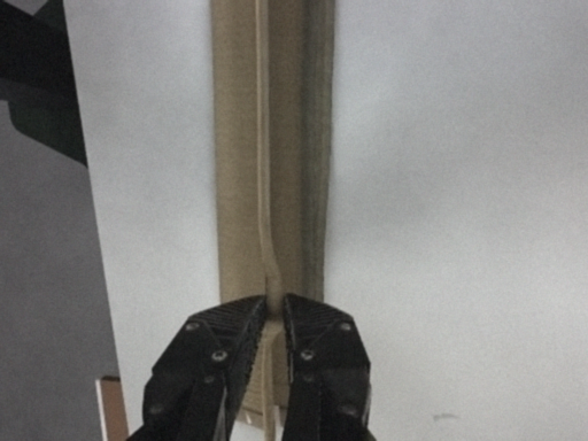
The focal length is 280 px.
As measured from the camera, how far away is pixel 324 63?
7.54 inches

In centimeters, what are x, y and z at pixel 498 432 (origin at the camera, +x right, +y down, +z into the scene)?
(14.8, 15.3, 20.4)

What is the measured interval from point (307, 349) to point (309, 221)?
0.115m

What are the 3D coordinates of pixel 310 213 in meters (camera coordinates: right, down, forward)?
(0.012, -0.005, 0.205)

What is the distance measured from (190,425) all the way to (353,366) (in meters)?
0.049

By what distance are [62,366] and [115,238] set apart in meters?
1.557

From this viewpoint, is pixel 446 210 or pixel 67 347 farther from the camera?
pixel 67 347

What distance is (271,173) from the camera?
207 mm

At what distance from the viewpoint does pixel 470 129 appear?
183mm

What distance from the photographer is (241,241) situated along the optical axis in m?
0.212

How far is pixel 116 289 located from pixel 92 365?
140.2 centimetres

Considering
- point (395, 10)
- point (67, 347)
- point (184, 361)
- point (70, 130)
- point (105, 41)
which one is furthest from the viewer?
point (67, 347)

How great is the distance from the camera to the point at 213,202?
22.6 cm

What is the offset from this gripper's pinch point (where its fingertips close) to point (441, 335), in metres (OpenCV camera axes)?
(0.117, 0.034, 0.036)

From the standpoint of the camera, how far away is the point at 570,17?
16.5 cm

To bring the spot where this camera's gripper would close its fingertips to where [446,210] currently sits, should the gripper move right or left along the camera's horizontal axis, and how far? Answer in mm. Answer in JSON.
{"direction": "right", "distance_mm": 114}

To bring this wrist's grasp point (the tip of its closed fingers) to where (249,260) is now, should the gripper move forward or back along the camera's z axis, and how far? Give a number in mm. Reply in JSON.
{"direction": "forward", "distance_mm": 45}

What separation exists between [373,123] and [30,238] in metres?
1.631

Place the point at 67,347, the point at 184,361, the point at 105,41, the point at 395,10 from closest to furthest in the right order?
the point at 184,361
the point at 395,10
the point at 105,41
the point at 67,347

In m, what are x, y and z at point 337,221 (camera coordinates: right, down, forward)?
(0.032, 0.000, 0.208)

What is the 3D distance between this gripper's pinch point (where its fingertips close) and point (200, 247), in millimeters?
98

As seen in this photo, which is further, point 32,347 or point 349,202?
point 32,347

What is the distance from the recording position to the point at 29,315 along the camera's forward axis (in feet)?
4.319

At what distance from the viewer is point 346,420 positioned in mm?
71

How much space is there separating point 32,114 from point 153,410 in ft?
3.502

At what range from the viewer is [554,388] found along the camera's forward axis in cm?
19.3
